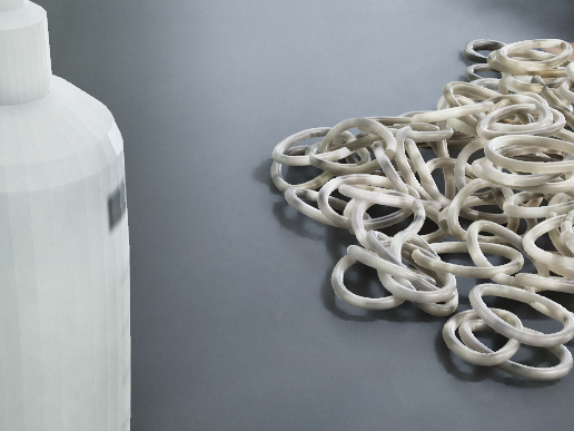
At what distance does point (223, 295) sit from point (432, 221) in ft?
0.24

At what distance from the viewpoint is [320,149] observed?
0.42 metres

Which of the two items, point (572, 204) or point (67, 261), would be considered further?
point (572, 204)

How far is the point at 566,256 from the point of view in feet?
1.18

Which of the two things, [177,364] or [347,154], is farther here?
[347,154]

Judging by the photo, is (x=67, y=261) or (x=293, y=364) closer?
(x=67, y=261)

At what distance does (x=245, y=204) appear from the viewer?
1.351ft

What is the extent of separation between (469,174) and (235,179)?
0.07 meters

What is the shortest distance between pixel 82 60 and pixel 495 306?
21.3 centimetres

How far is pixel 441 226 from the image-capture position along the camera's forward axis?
0.39 meters

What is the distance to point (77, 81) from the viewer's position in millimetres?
492

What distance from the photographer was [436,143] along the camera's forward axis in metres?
0.41

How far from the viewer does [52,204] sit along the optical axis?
9.17 inches

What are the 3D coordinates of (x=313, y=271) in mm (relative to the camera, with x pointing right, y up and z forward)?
(7, -15, 378)

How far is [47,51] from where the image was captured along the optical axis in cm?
23.8

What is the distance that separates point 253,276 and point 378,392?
61 millimetres

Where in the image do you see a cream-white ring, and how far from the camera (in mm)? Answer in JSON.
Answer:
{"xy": [537, 43], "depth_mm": 459}

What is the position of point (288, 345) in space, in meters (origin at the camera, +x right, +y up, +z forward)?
(0.000, -0.032, 0.345)
